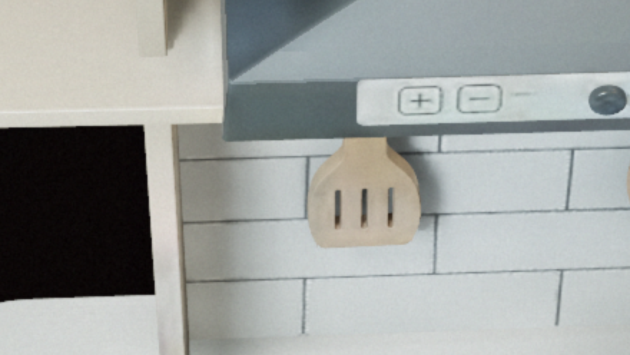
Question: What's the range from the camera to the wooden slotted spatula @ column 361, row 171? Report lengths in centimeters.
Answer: 144

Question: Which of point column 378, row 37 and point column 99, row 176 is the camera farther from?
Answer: point column 99, row 176

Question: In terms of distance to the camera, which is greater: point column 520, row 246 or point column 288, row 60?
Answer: point column 520, row 246

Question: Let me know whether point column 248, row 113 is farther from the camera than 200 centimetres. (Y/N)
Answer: N.

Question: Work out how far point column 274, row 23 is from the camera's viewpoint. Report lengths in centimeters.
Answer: 127

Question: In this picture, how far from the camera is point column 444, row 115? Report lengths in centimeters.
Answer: 128

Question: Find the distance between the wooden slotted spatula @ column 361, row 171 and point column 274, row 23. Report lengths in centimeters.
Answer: 17

